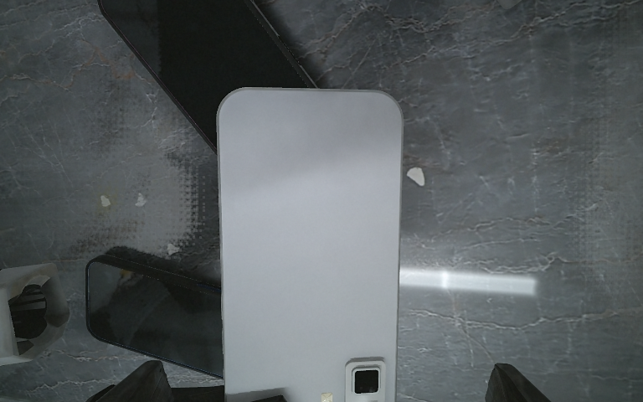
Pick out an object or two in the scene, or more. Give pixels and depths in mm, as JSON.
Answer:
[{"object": "phone", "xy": [318, 170], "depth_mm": 144}]

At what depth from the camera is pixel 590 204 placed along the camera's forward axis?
20.9 centimetres

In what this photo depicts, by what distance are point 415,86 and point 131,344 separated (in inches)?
11.09

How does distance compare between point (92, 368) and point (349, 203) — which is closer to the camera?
point (349, 203)

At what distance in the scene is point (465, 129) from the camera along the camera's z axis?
21.1cm

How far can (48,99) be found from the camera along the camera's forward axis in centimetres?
25.9

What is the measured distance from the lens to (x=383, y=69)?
211mm

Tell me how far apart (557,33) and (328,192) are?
148 millimetres

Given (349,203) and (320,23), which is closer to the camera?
(349,203)

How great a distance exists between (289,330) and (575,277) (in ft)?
0.59

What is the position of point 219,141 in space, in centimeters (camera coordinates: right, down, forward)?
(-3.8, -2.2, 13.9)

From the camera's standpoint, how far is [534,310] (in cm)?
23.4

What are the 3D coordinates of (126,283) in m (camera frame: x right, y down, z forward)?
(-0.145, 0.061, 0.278)

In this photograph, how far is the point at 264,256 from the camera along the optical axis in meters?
0.15

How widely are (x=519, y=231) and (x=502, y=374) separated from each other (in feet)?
0.52

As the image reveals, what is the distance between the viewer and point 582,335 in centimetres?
23.2

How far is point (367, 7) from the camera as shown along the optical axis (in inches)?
7.99

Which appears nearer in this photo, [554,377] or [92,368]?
[554,377]
